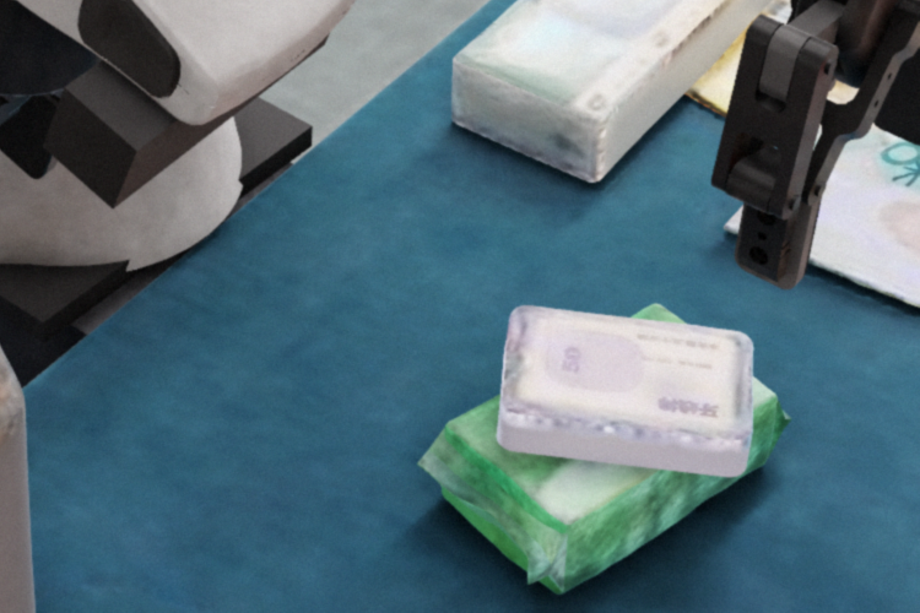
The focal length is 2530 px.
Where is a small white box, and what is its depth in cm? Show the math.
Pixel: (685, 413)
Opposite edges: (501, 376), (753, 406)
Span in the image = sqrt((753 - 501)**2 + (406 - 376)**2) = 254 px
True span ~ 9.2 cm
Depth = focal length * true span / span in the image = 2530 * 9.2 / 254 = 91.6 cm
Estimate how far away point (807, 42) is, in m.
0.719
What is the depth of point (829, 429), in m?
1.000
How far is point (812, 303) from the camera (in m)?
1.057
